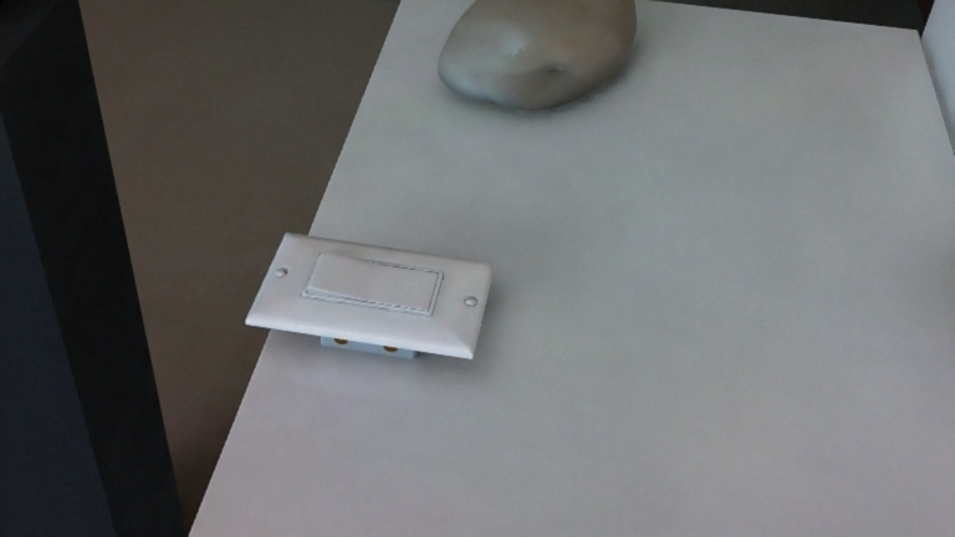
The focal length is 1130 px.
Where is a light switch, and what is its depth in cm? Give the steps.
Location: (355, 315)
Edges: (262, 282), (482, 315)
Size in the image = √((482 - 262)² + (315 - 282)²) = 222 px
Physical size ≈ 11.4 cm
Distance = focal length × physical size / size in the image = 1130 × 11.4 / 222 = 58.0 cm
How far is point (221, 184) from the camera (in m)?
1.906
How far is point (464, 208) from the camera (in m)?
0.684
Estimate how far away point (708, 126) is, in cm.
76.3
